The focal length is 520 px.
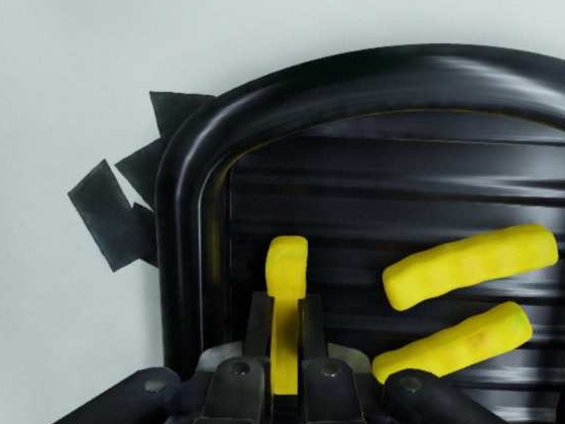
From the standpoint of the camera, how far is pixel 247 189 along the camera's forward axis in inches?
6.51

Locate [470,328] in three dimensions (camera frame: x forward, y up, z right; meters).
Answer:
(0.170, -0.039, 0.062)

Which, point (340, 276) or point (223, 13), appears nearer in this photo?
point (223, 13)

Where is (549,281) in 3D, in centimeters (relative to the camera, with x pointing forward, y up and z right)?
(17.0, -2.3, 8.9)

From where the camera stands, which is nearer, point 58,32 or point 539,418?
point 58,32

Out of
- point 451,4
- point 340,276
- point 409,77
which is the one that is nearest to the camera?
point 409,77

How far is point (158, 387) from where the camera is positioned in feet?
0.380

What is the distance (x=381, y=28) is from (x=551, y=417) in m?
0.151

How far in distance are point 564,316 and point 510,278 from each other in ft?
0.084

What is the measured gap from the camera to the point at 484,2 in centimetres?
14.7

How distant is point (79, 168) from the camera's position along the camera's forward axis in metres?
0.169

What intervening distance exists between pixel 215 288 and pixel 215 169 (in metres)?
0.037

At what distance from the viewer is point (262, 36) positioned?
0.153 meters

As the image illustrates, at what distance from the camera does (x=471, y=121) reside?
13.3cm

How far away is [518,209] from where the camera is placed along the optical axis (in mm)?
163

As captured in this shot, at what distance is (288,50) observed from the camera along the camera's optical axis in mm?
154

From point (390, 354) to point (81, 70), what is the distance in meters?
0.136
